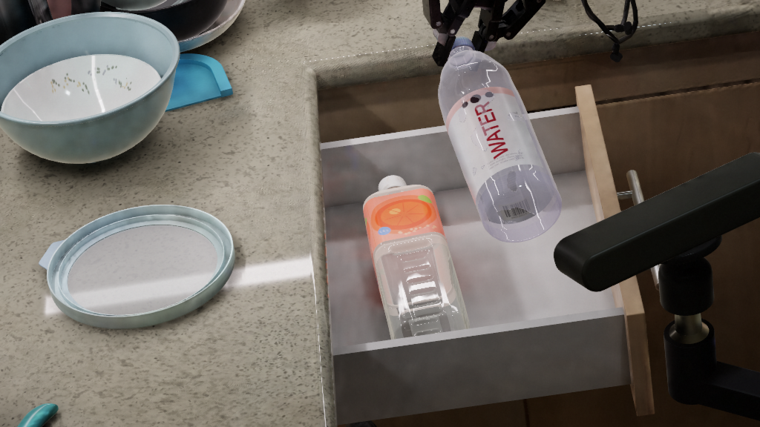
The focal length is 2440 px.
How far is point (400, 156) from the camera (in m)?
2.668
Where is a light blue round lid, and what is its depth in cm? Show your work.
Position in the image: (113, 285)
Edges: (52, 296), (231, 236)
Size in the image = √((231 − 52)² + (296 − 236)²) = 189 px
Physical size ≈ 18.9 cm
Depth = focal length × physical size ÷ size in the image = 2440 × 18.9 ÷ 189 = 244.0 cm
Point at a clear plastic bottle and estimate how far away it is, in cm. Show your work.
Position in the image: (421, 253)
Edges: (374, 271), (449, 253)
Size in the image = √((449 − 374)² + (271 − 253)²) = 77 px
Physical size ≈ 8.0 cm
Depth = focal length × physical size ÷ size in the image = 2440 × 8.0 ÷ 77 = 253.5 cm
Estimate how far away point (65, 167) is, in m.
2.606
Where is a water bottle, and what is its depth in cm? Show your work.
Position in the image: (488, 97)
Edges: (457, 157), (532, 128)
Size in the image = √((532 − 457)² + (157 − 128)²) = 80 px
Physical size ≈ 8.0 cm
Depth = focal length × physical size ÷ size in the image = 2440 × 8.0 ÷ 80 = 244.0 cm
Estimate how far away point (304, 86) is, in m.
2.676
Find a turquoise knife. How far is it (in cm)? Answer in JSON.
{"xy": [43, 413], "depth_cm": 225.0}
